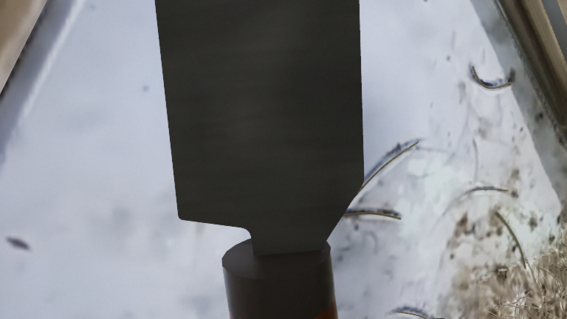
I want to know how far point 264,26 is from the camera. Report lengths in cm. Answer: Depth: 12.0 cm.
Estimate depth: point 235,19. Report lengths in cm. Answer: Around 11.9 cm.
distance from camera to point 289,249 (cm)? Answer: Looks like 13.3 cm.
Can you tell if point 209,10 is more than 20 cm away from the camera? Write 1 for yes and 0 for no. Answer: 0
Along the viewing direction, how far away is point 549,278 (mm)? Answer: I'd estimate 329 mm.
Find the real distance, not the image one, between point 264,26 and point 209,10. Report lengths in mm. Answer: Looks like 15 mm.
